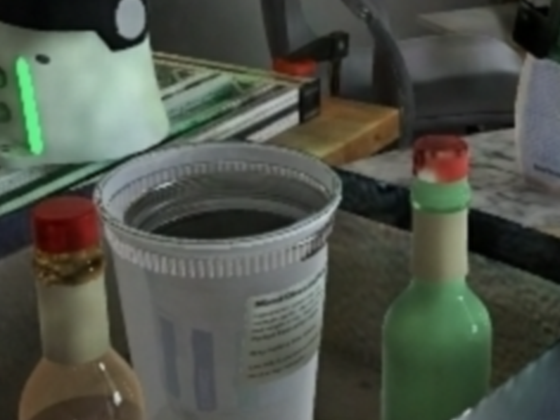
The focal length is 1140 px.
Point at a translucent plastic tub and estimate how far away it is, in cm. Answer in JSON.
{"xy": [191, 319], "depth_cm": 50.9}
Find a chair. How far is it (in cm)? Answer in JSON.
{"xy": [392, 65], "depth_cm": 136.8}
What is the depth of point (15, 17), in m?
0.888
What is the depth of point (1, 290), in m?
0.573
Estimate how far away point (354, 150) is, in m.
1.107
